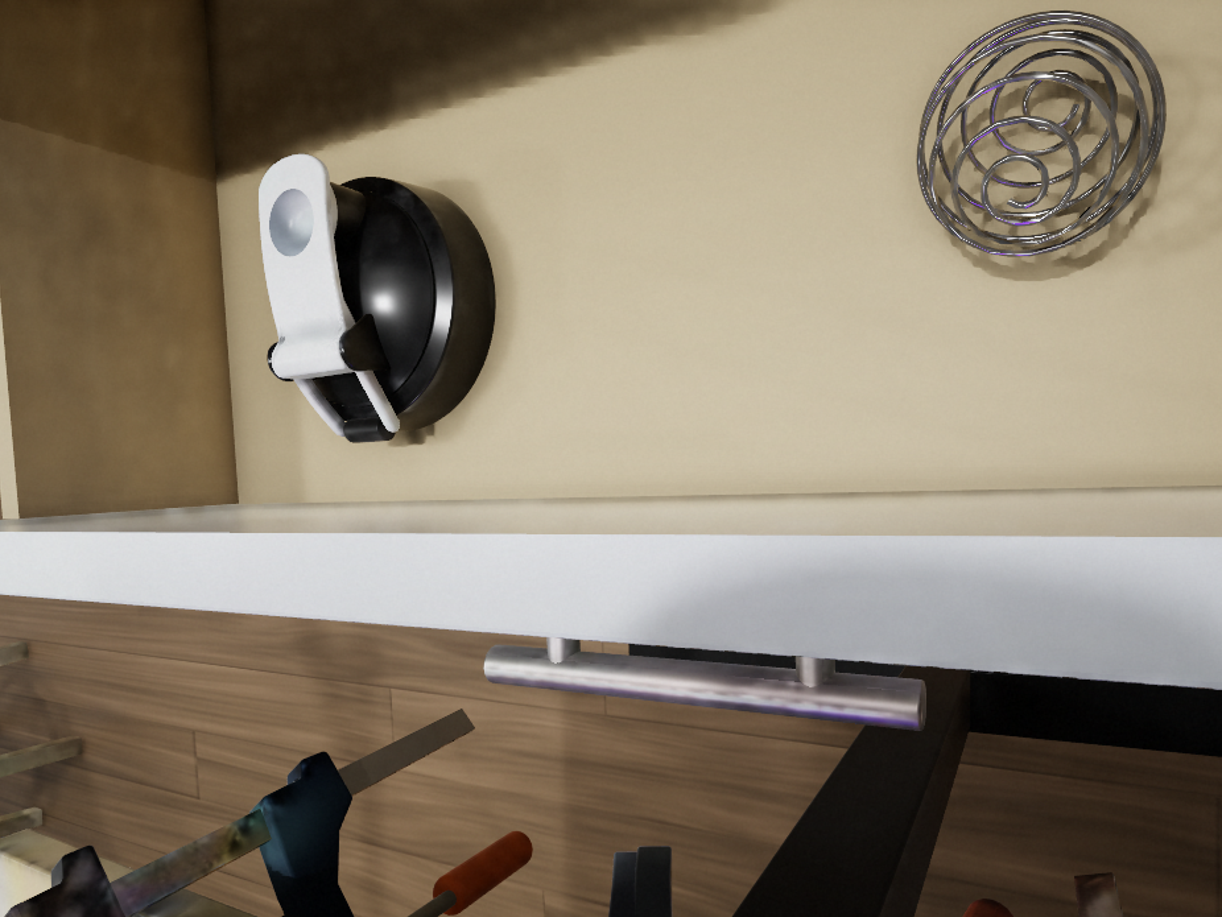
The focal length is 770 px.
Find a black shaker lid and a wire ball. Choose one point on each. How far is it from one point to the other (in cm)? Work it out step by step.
Black shaker lid: at (350, 319), depth ≈ 26.8 cm
Wire ball: at (1159, 124), depth ≈ 16.7 cm
Gap across the image ≈ 21.6 cm
Depth gap = 26.8 - 16.7 = 10.1 cm
Distance = √(gap across the image² + depth gap²) = √(21.6² + 10.1²) = 23.8 cm
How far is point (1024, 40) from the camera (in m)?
0.162
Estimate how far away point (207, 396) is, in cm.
35.3
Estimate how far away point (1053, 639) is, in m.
0.102
